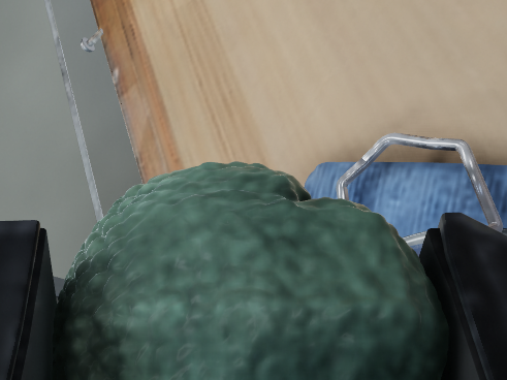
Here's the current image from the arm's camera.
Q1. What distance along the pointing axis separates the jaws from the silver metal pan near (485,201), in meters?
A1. 0.057 m

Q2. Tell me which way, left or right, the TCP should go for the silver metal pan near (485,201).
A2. right

